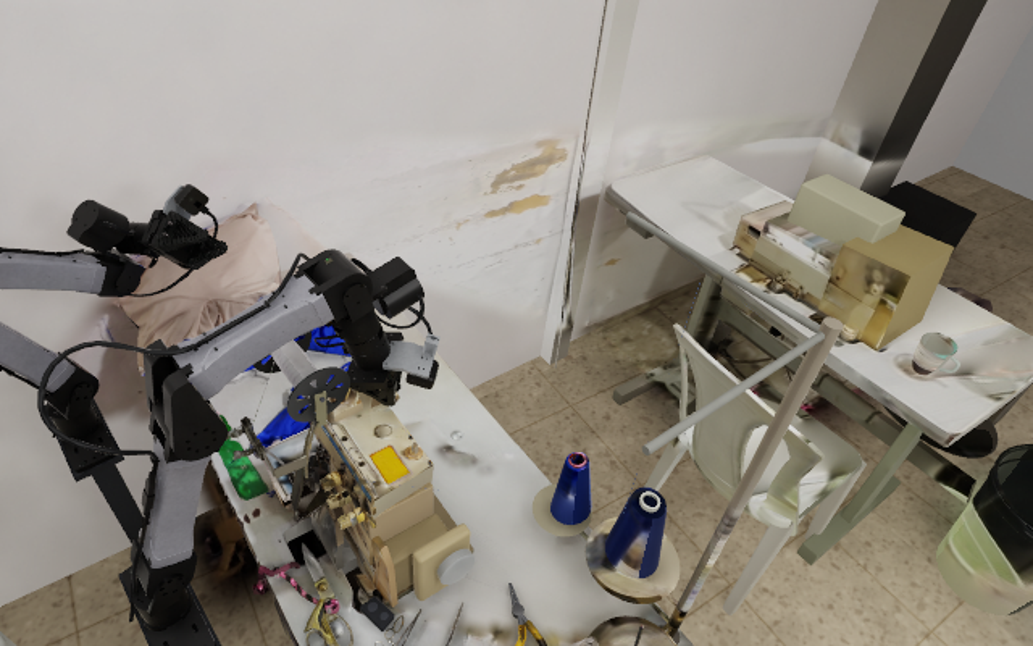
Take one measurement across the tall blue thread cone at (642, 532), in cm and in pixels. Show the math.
True span: about 7.9 cm
Edge pixels: (611, 528), (663, 536)
Span in pixels = sqrt((663 - 611)^2 + (536 - 528)^2) = 53 px
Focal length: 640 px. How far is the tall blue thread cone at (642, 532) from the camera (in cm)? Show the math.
Distance = focal length * true span / span in pixels = 640 * 7.9 / 53 = 95.4 cm
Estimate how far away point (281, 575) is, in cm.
102.5
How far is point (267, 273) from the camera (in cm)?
140.8
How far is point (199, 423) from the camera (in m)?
0.761
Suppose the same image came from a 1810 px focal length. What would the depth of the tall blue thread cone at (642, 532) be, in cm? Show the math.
Distance = focal length * true span / span in pixels = 1810 * 7.9 / 53 = 269.8 cm
